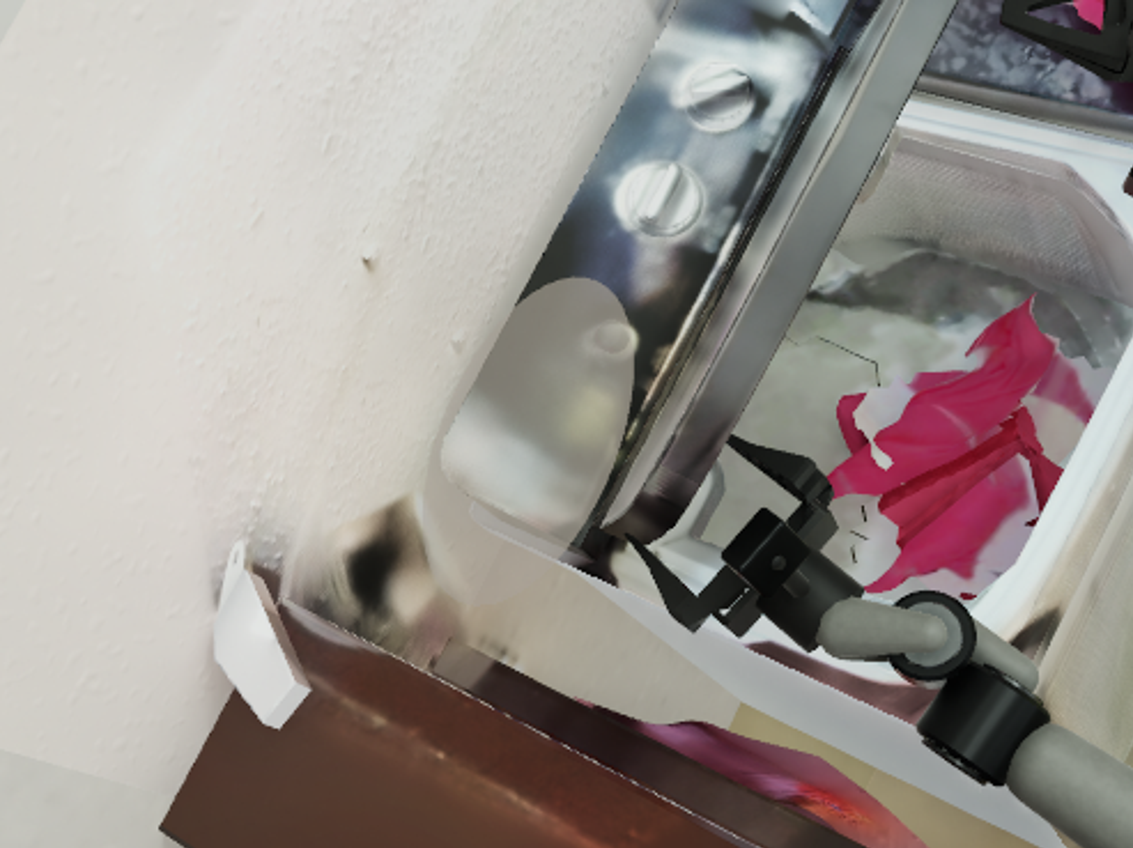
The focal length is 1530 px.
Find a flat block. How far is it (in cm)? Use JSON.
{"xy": [260, 646], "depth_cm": 105.8}
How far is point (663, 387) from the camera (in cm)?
117.2
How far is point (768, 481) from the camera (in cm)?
142.1
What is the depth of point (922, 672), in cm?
95.9
